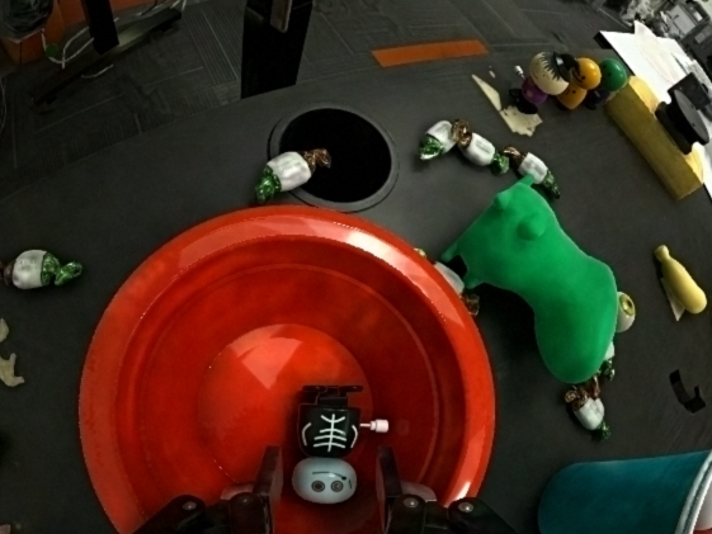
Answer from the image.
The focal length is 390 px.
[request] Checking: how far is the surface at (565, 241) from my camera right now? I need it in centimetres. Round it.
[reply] about 20 cm
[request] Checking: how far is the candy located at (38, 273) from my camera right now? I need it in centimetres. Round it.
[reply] about 16 cm
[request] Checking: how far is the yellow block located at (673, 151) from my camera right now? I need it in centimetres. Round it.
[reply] about 33 cm
